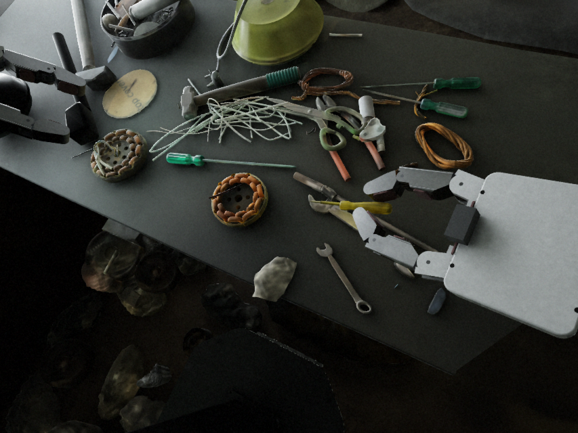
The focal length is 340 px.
Which is farther from the spot the photo was taken from, the point at <1, 379> or the orange copper coil seen at <454, 164>?
A) the point at <1, 379>
B) the orange copper coil seen at <454, 164>
A) the point at <1, 379>
Any idea how far the yellow screwdriver seen at <386, 210> is from the brown copper wire coil seen at <318, 89>?
A) 656 millimeters
B) 347 millimeters
B) 347 millimeters
Say which is more distant from the camera: the yellow screwdriver seen at <386, 210> or the orange copper motor stator seen at <247, 180>.
A) the orange copper motor stator
B) the yellow screwdriver
A) the orange copper motor stator
how far the orange copper motor stator seen at <247, 180> from the orange copper coil seen at <454, 164>
A) 656 millimeters
B) 373 millimeters
B) 373 millimeters
Range to the brown copper wire coil seen at <318, 89>?
A) 729 millimeters
B) 2551 millimeters
C) 4771 millimeters
D) 1364 millimeters
A) 729 millimeters
Would you say the point at <407, 187> is behind the point at <188, 163>, depth-wise, from the camera's view?
A) No
B) Yes
A) No
How much distance separates the camera from the point at <493, 180>?
A) 40 millimeters
B) 406 millimeters
C) 188 millimeters
D) 87 millimeters
B) 406 millimeters
